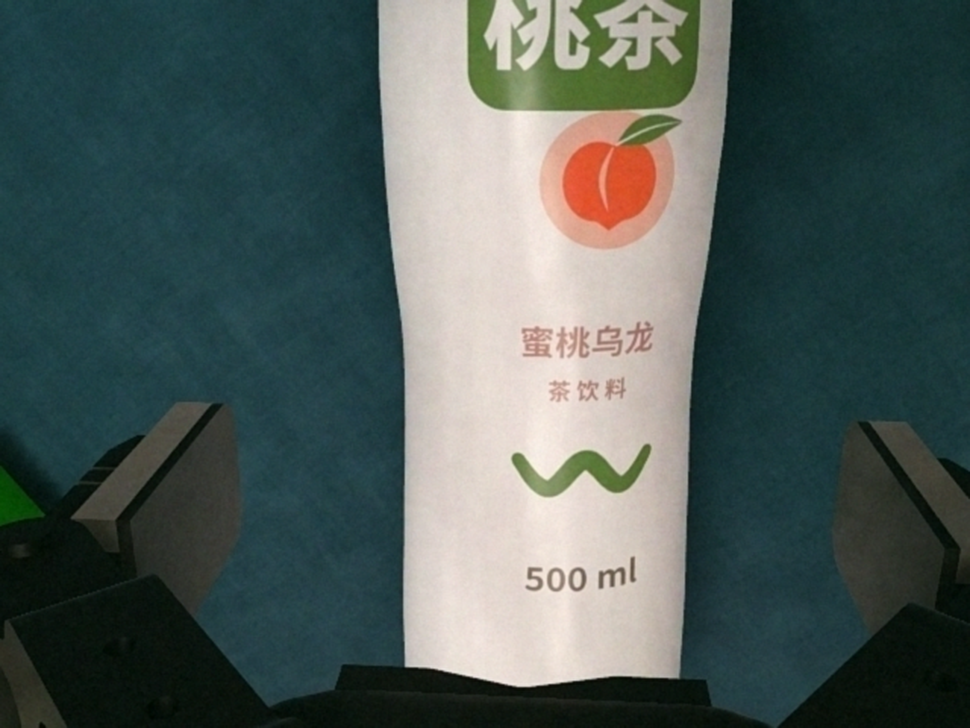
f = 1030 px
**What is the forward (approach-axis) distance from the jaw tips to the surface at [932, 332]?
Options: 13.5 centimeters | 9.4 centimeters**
9.4 centimeters

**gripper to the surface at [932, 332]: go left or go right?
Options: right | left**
right

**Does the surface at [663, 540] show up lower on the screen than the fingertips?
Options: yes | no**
yes

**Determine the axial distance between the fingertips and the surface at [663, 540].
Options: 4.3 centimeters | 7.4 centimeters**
4.3 centimeters

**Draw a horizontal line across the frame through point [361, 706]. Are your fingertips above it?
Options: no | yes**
yes

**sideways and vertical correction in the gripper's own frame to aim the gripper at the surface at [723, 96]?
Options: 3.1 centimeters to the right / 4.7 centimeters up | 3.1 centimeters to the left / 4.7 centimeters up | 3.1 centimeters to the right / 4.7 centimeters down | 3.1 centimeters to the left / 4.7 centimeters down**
3.1 centimeters to the right / 4.7 centimeters up

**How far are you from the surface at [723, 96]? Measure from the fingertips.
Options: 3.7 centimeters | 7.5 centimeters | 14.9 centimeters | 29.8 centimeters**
7.5 centimeters

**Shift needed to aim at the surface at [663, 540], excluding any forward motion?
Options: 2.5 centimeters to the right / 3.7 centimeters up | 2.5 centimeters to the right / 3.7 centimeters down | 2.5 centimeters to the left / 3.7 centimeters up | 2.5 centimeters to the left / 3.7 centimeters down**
2.5 centimeters to the right / 3.7 centimeters down

